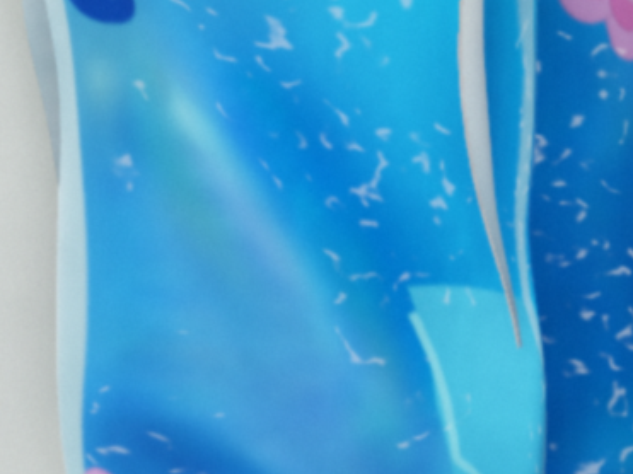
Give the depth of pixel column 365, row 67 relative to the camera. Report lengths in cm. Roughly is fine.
13 cm
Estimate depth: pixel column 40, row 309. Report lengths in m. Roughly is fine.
0.18 m
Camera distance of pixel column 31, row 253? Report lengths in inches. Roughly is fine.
7 in
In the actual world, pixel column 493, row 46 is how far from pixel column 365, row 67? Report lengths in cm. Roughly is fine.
2 cm
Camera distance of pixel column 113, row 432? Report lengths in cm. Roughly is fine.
15 cm
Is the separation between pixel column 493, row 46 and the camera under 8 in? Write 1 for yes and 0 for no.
1
